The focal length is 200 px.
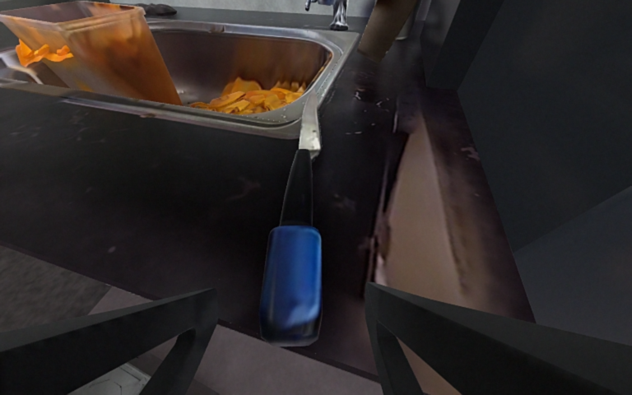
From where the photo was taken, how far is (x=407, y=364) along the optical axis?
57mm

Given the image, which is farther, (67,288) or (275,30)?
(67,288)

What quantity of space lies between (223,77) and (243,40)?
0.10 metres

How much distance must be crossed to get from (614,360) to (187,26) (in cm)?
67.1

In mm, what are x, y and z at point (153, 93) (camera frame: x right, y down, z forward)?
(-279, -179, 350)

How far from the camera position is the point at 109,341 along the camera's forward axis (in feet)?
0.13

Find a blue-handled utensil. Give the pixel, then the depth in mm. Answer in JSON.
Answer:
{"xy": [290, 314], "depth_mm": 70}

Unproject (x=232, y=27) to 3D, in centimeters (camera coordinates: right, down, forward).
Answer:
(-17.8, -36.3, 43.5)

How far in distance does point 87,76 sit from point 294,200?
405 mm

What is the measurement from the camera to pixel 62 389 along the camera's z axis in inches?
1.28

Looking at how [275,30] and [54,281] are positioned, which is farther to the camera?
[54,281]

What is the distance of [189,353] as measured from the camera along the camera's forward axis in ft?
0.21

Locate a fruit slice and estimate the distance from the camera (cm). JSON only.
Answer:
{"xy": [224, 102], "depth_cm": 31.5}

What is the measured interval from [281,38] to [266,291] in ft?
1.60

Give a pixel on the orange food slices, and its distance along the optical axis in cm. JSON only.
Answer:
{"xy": [23, 53], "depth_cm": 30.8}

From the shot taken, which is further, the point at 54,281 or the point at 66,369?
the point at 54,281

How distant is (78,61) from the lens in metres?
0.27

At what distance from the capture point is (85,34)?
25.7 centimetres

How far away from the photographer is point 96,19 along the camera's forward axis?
0.26m

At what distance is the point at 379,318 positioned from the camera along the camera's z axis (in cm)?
6.1
